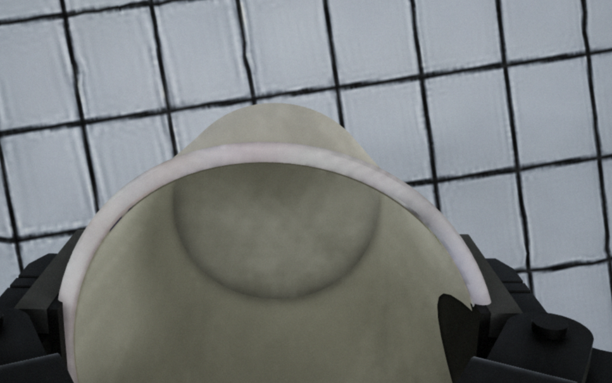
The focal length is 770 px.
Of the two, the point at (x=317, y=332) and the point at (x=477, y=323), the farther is the point at (x=317, y=332).
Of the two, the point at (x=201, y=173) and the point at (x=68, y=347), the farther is the point at (x=201, y=173).
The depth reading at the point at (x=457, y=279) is 12.4 centimeters.
